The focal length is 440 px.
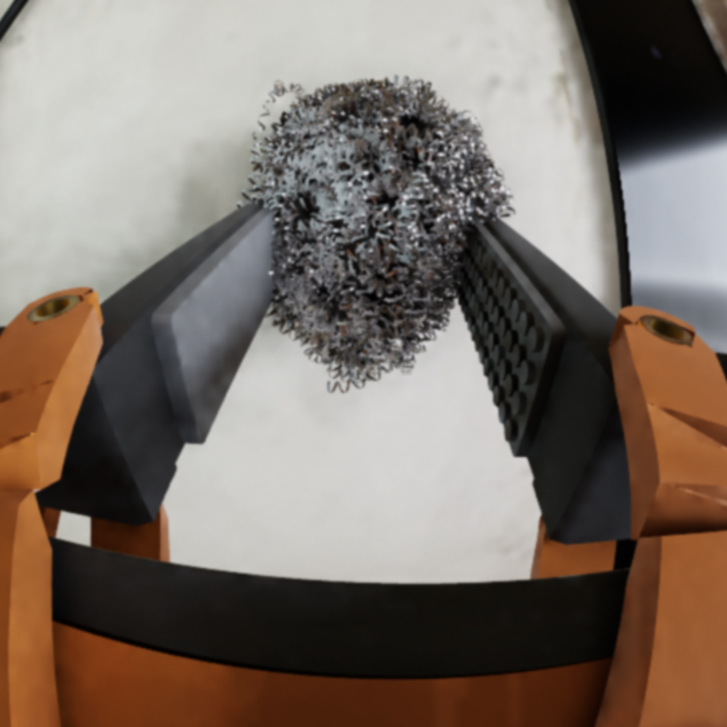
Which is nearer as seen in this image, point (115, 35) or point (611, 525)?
point (611, 525)

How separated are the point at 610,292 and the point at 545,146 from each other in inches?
2.06

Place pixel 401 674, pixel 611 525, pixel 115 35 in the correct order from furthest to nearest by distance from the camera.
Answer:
pixel 115 35, pixel 611 525, pixel 401 674

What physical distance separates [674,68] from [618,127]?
41 millimetres

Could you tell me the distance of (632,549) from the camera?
0.473 ft

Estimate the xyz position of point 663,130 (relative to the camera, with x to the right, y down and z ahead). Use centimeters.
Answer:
(10.0, -8.0, 10.9)

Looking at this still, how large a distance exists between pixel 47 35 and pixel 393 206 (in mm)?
171

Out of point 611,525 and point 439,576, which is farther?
point 439,576

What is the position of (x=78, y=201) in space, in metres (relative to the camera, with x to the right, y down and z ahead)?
(-0.102, -0.059, 0.126)

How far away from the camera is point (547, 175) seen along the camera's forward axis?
122 mm

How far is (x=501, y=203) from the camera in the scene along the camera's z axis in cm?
8.6

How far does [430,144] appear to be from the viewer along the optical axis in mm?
80

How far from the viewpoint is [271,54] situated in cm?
11.5

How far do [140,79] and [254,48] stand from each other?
4.2 cm

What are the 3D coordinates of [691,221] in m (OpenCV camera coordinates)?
(0.112, -0.050, 0.116)

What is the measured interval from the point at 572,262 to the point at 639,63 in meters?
0.079

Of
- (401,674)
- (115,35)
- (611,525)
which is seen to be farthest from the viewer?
(115,35)

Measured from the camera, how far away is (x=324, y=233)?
0.088 metres

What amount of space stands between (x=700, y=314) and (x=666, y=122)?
69mm

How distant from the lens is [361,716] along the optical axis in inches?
0.55

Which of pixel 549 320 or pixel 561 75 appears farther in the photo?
pixel 561 75

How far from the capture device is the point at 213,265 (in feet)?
0.200

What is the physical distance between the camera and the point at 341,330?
9.3 cm
